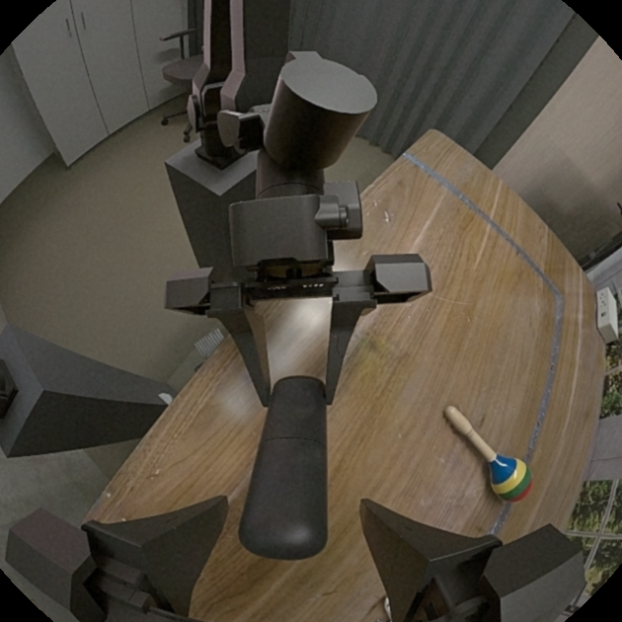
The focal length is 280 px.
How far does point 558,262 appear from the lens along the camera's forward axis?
47.6cm

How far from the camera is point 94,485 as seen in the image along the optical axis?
0.704 m

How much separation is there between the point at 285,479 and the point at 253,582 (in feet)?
0.784

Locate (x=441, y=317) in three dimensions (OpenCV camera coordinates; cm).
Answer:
(17.9, 0.9, 34.9)

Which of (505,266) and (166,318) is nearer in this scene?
(505,266)

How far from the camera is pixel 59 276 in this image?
3.497 ft

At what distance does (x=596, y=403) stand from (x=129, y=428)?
113.4cm

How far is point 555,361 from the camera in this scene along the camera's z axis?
371mm

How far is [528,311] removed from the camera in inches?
15.47

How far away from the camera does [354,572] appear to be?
8.56 inches

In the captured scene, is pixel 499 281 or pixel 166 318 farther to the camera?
pixel 166 318

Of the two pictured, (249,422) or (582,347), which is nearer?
(249,422)

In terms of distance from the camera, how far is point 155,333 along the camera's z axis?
42.96 inches

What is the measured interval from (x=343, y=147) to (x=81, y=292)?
1505 mm

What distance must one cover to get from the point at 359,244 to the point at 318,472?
0.302 meters

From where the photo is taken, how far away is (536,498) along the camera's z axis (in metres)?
0.276

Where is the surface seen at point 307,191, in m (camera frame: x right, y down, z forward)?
(-0.002, -0.085, 0.184)

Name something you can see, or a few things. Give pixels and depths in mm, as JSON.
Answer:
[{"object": "white power outlet box", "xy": [609, 322], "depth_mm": 401}, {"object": "maraca", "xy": [510, 472], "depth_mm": 244}]
